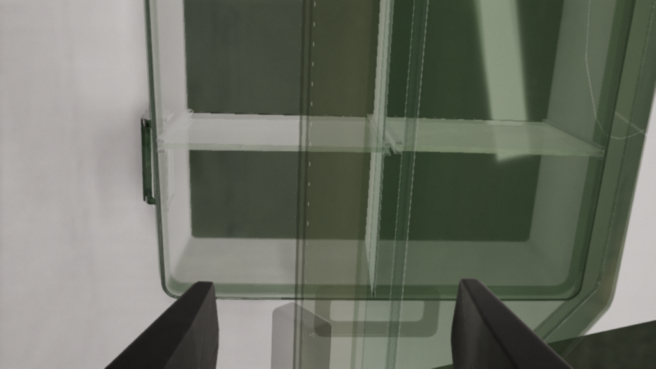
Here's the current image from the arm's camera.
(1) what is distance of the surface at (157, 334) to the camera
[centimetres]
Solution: 9.0 centimetres
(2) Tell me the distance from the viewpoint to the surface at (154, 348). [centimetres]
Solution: 8.6 centimetres
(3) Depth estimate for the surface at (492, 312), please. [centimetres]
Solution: 9.4 centimetres
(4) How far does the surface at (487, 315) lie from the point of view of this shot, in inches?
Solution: 3.7 inches
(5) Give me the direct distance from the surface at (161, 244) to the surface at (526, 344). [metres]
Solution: 0.129 metres
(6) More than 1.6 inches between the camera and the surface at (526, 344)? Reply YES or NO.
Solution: YES
